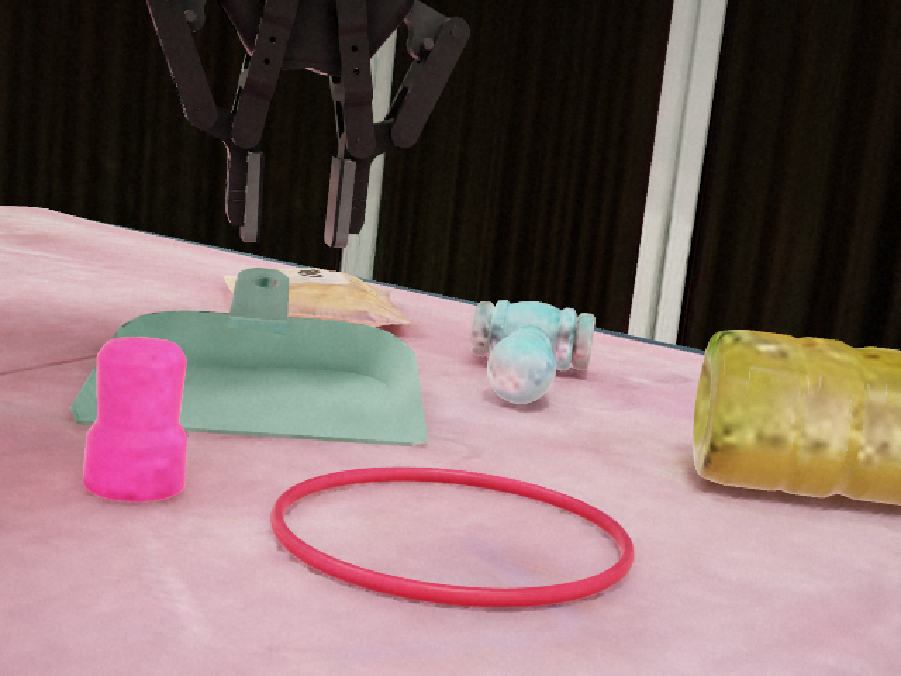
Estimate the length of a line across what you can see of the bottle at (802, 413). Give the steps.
Real size ≈ 6.1 cm
Edge pixels: (793, 493), (811, 336)
Size in the image = √((811 - 793)² + (493 - 336)²) = 158 px
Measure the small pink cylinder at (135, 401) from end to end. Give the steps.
Real size ≈ 5.2 cm
Edge pixels: (135, 336), (135, 501)
Size in the image = 501 - 336 = 165 px
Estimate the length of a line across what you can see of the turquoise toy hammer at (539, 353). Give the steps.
Real size ≈ 6.6 cm
Edge pixels: (470, 345), (589, 360)
Size in the image = √((589 - 470)² + (360 - 345)²) = 120 px
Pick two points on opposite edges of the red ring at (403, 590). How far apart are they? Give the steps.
Real size ≈ 11.2 cm
Edge pixels: (270, 516), (634, 557)
Size in the image = √((634 - 270)² + (557 - 516)²) = 366 px
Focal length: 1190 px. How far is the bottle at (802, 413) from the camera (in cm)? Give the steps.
Distance from the camera = focal length × real size / size in the image = 1190 × 6.1 / 158 = 45.9 cm
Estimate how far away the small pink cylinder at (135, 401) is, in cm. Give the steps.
Distance from the camera = focal length × real size / size in the image = 1190 × 5.2 / 165 = 37.5 cm
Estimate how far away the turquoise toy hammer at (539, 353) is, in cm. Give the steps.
Distance from the camera = focal length × real size / size in the image = 1190 × 6.6 / 120 = 65.5 cm
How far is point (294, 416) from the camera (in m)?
0.50
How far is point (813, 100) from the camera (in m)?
1.17
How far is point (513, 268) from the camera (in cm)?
148.2
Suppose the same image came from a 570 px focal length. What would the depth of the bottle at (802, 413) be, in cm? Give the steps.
Distance from the camera = focal length × real size / size in the image = 570 × 6.1 / 158 = 22.0 cm
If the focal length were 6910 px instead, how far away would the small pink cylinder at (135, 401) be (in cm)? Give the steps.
Distance from the camera = focal length × real size / size in the image = 6910 × 5.2 / 165 = 217.8 cm
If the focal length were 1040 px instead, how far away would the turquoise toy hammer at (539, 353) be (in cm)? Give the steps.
Distance from the camera = focal length × real size / size in the image = 1040 × 6.6 / 120 = 57.2 cm
